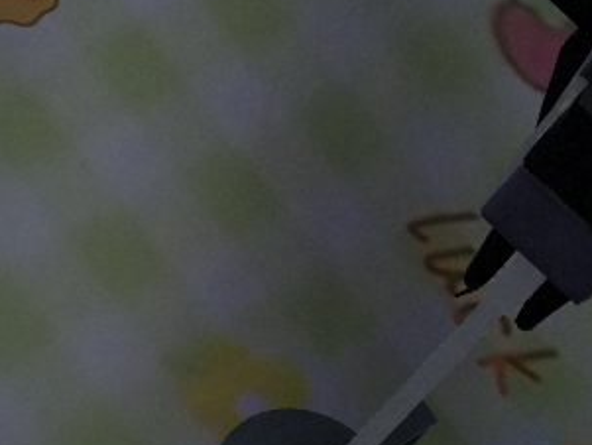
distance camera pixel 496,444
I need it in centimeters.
141 centimeters
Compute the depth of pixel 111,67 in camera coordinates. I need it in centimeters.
142 centimeters
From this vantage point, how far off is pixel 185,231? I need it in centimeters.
140 centimeters
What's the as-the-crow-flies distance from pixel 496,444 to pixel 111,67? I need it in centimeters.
15 centimeters
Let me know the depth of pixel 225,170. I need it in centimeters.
142 centimeters
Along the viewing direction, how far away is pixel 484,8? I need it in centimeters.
150 centimeters
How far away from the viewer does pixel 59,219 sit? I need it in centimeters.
139 centimeters
